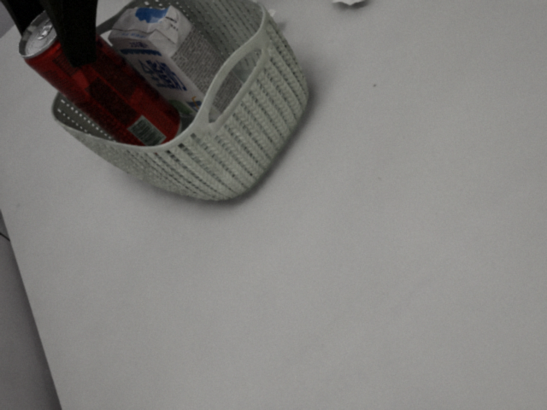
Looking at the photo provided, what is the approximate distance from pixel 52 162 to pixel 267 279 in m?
0.370

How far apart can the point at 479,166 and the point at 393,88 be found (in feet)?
0.407

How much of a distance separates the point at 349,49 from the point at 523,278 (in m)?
0.297

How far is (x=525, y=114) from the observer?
0.631 metres

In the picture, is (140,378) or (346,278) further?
(140,378)

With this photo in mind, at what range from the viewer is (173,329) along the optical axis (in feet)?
2.322

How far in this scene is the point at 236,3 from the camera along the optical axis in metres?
0.759

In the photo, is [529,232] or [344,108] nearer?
[529,232]

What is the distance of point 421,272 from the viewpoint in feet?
1.979

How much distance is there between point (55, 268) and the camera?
845mm

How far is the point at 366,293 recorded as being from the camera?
62.0 centimetres

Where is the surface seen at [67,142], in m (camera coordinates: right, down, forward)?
(-0.213, -0.065, 0.968)

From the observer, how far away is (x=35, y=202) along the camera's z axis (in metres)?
0.935

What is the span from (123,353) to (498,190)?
312mm

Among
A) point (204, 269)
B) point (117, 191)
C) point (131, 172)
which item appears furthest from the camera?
point (117, 191)

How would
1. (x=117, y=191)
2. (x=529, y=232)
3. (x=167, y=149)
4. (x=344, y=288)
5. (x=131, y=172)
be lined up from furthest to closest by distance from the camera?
(x=117, y=191), (x=131, y=172), (x=167, y=149), (x=344, y=288), (x=529, y=232)

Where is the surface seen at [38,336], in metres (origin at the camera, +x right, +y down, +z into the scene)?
(-0.206, 0.115, 0.821)

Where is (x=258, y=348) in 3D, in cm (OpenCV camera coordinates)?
(-1.0, 9.9, 64.6)

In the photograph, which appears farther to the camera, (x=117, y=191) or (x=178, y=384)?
(x=117, y=191)

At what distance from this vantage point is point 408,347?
0.576 meters

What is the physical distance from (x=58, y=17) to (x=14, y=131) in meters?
0.376

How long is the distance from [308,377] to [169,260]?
198 millimetres

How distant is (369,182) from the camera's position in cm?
67.9
